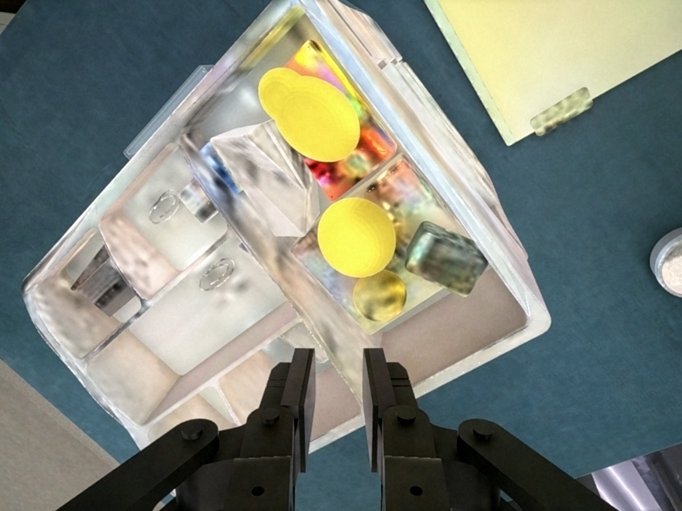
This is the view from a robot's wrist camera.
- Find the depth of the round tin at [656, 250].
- 38.9cm
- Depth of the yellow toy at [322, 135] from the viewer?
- 16.5cm
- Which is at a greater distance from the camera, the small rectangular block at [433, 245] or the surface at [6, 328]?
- the surface at [6, 328]
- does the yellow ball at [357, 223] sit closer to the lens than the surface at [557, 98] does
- yes
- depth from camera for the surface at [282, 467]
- 9.6cm
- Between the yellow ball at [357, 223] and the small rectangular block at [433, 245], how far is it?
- 3.2cm
